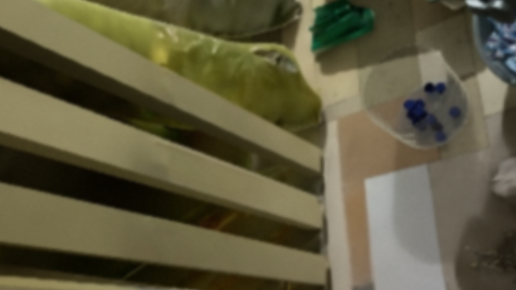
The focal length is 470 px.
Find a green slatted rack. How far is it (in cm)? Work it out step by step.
Position in the image: (342, 19)
Opposite edges: (312, 32), (368, 8)
Span in the image = √((368 − 312)² + (32 − 8)²) = 61 px
Physical span ≈ 20.4 cm
Distance = focal length × physical span ÷ span in the image = 470 × 20.4 ÷ 61 = 157.2 cm
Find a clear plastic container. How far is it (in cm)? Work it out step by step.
Position in the image: (380, 99)
Opposite edges: (379, 62), (453, 136)
Span in the image = √((453 − 379)² + (136 − 62)²) = 105 px
Physical span ≈ 28.0 cm
Distance = focal length × physical span ÷ span in the image = 470 × 28.0 ÷ 105 = 125.3 cm
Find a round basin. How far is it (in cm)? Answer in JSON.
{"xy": [482, 25], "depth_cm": 117.1}
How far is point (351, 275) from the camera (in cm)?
135.6
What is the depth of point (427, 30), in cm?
142.5
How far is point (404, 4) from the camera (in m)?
1.503
